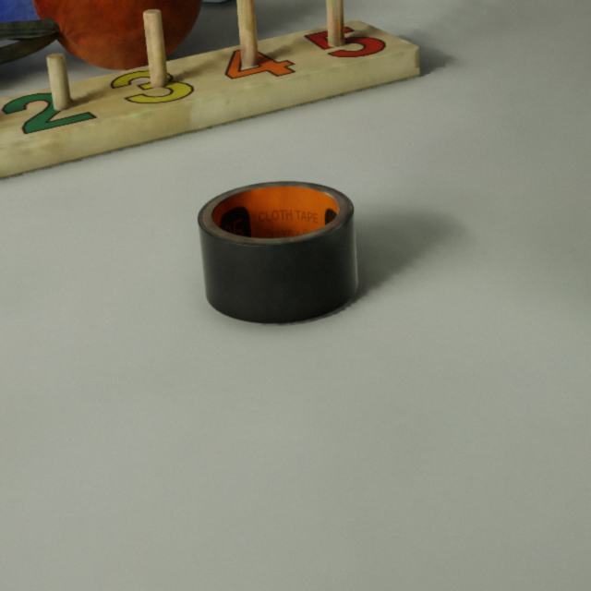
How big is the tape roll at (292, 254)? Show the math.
Physical size: about 4.5 cm
Opposite edges: (201, 257), (355, 246)
Apparent size = sqrt((355 - 201)^2 + (257 - 246)^2) = 154 px
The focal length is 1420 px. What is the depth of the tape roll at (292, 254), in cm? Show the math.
Depth = focal length * physical size / apparent size = 1420 * 4.5 / 154 = 41.5 cm
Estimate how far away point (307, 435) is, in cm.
35.4
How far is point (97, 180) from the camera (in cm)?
51.2
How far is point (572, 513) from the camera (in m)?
0.32
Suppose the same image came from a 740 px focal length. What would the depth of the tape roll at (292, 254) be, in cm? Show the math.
Depth = focal length * physical size / apparent size = 740 * 4.5 / 154 = 21.6 cm
